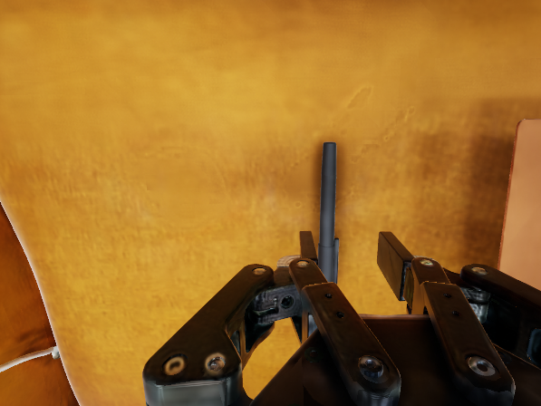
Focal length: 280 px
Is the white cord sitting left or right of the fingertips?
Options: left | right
left

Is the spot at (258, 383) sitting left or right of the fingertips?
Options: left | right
left

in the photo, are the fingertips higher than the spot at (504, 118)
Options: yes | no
no

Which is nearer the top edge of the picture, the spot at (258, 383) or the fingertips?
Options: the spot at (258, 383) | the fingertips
the fingertips

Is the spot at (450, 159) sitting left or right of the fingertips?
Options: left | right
right

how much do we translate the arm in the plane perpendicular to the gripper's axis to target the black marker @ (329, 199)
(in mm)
Left: 1 millimeter and up: 13 millimeters

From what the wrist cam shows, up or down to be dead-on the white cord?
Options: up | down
down

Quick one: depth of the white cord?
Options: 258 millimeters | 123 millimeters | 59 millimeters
258 millimeters

